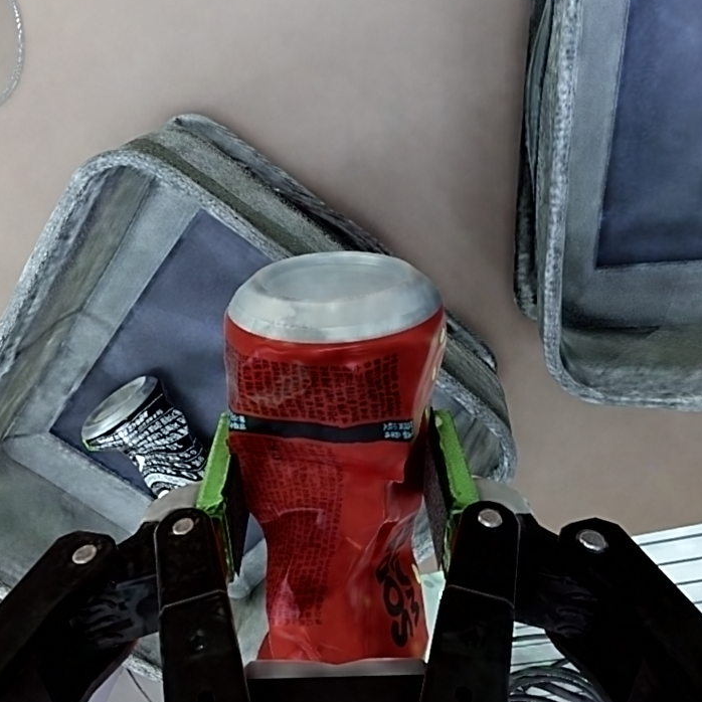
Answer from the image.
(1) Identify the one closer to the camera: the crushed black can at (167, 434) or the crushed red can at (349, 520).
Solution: crushed red can
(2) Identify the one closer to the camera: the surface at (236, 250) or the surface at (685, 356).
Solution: surface at (685, 356)
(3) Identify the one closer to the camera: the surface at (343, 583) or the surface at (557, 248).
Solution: surface at (343, 583)
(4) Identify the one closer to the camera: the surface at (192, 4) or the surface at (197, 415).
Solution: surface at (192, 4)
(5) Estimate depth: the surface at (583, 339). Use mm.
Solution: 272
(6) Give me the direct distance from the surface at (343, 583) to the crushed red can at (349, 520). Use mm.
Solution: 17
